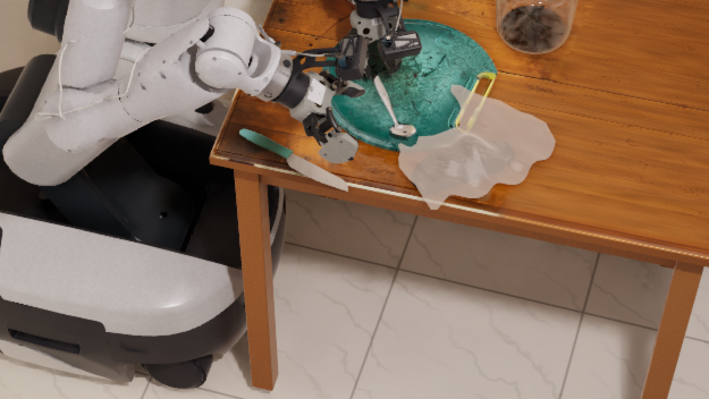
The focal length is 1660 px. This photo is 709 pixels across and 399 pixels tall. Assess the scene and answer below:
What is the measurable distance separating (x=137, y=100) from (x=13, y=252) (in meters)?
0.85

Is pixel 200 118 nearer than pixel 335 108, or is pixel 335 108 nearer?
pixel 335 108

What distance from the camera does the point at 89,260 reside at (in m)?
3.20

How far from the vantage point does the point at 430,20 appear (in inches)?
117.34

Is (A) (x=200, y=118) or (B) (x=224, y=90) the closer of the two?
(B) (x=224, y=90)

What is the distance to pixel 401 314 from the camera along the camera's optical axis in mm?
3558

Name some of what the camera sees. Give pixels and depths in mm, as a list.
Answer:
- knife (251, 136): 2806 mm
- metal spoon (382, 93): 2870 mm

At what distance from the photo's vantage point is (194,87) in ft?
7.96

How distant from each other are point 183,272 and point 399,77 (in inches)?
24.26

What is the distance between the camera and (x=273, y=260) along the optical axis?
3.39 meters

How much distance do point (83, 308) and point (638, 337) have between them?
1.17 meters

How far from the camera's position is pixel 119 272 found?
318.5 cm

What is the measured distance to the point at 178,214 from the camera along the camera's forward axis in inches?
134.82

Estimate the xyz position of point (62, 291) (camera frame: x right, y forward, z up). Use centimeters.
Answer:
(-55.6, 317.6, -17.6)

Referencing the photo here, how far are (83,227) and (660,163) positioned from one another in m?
1.21

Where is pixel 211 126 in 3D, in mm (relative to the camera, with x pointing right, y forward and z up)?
(-293, 3413, 150)

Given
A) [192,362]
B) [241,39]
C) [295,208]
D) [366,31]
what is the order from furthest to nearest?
[295,208]
[192,362]
[366,31]
[241,39]

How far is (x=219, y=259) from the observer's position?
11.018 feet
